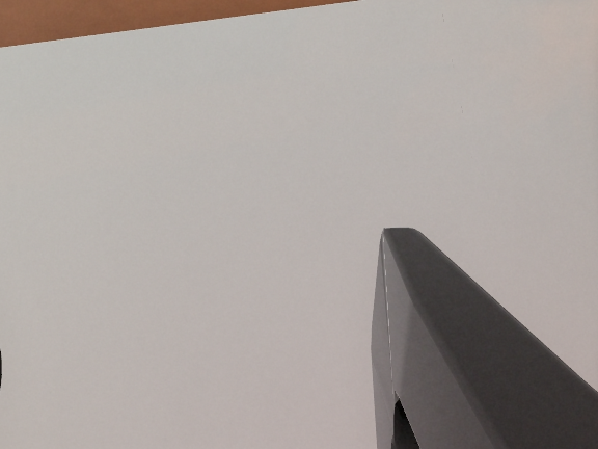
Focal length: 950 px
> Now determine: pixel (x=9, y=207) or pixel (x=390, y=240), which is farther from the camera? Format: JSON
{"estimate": "pixel (x=9, y=207)"}
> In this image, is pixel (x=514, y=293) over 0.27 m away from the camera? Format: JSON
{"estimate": false}
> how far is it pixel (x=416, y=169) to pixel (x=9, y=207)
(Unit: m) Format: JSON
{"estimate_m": 0.079}
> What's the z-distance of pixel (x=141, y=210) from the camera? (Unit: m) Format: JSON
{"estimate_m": 0.180}
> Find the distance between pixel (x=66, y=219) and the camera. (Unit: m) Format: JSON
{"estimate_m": 0.180}
